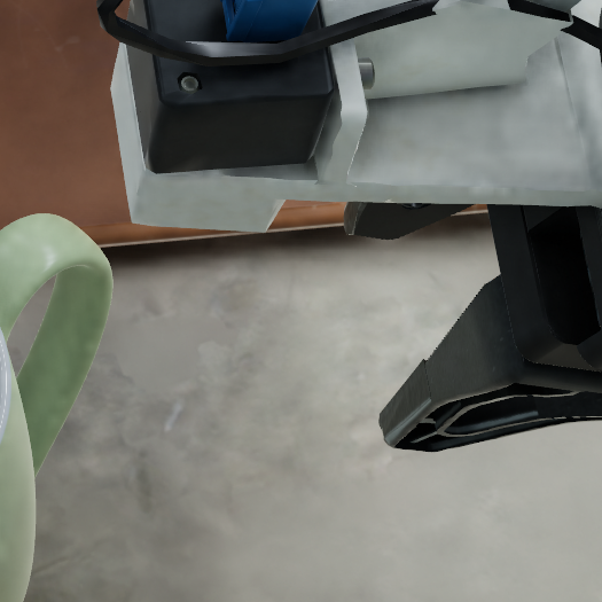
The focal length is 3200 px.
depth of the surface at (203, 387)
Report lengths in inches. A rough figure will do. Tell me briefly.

31 in from the camera.

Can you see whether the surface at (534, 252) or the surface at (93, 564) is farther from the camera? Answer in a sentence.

I think the surface at (93, 564).

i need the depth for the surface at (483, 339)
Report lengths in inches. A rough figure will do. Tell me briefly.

23 in.

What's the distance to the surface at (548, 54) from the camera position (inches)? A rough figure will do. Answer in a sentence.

It's 22 in away.

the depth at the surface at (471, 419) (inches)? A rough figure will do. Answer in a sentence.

I'd estimate 25 in.

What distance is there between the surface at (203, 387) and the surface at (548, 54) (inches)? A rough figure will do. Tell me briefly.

10 in

